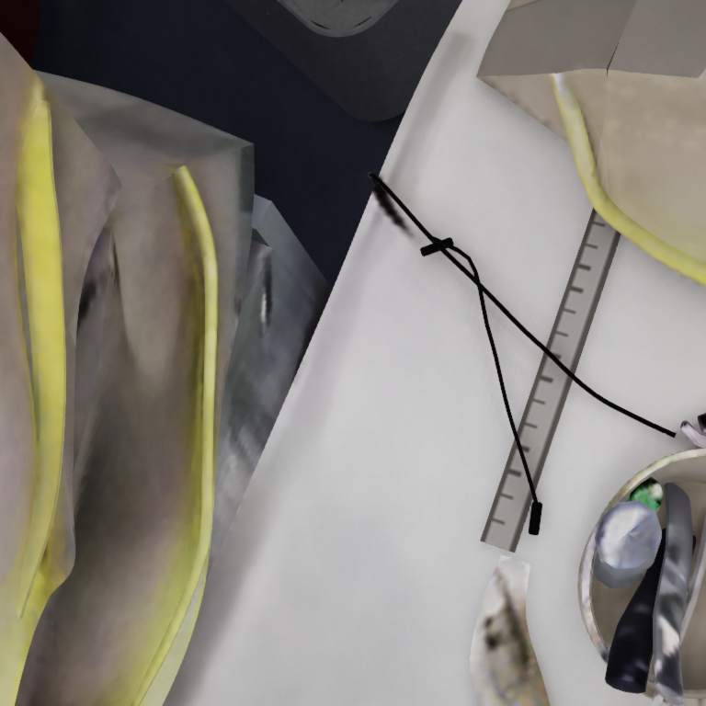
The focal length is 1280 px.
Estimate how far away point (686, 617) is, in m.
0.481
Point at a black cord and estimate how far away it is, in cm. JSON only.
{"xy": [527, 333], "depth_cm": 57.8}
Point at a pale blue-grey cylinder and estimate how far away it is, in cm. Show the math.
Location: (620, 546)
Edges: (595, 534), (656, 554)
Apparent span = sqrt((656 - 595)^2 + (554 - 534)^2) = 64 px
True span ≈ 2.2 cm
Depth = focal length * true span / apparent span = 1280 * 2.2 / 64 = 44.0 cm
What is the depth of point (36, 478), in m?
0.326
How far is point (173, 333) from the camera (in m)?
0.455
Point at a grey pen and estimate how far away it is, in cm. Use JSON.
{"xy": [669, 619], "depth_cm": 46.6}
